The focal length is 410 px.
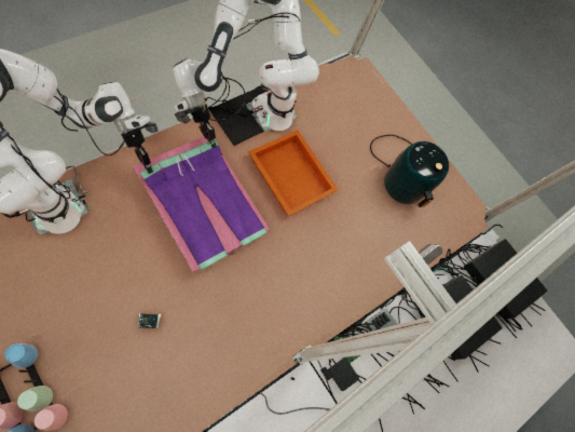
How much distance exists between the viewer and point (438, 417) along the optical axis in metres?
1.67

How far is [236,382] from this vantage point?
1.58 meters

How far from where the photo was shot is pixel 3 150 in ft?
4.07

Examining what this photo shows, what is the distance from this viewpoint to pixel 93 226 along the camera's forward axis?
170.3cm

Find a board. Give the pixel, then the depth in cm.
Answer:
(226, 237), 170.0 cm

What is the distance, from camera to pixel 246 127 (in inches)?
78.25

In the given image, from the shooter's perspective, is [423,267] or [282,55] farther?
[282,55]

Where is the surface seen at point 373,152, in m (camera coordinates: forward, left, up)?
(2.070, -0.440, 0.322)

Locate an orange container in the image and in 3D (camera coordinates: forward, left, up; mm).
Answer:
(289, 178), at (1931, -11, 176)

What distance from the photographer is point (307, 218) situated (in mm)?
1878

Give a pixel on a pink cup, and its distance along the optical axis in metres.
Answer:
[57,414], 1.369 metres

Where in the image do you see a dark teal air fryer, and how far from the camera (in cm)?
[420, 170], 176.2 cm

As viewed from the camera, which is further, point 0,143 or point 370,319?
point 370,319

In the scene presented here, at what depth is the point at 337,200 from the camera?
1.94m

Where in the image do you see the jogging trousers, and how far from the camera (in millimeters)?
[216, 174], 1789 millimeters

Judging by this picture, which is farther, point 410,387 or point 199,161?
point 199,161

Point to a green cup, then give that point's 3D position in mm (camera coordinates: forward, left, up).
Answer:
[31, 395], at (1353, 834, -586)

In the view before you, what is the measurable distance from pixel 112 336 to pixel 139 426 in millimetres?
337

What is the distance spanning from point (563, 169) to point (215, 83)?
4.647ft

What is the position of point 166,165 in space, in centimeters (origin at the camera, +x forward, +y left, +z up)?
(172.7, 50.7, 21.1)

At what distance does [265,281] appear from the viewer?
5.711 ft

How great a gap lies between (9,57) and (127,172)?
0.68 meters

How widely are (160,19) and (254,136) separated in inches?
67.75
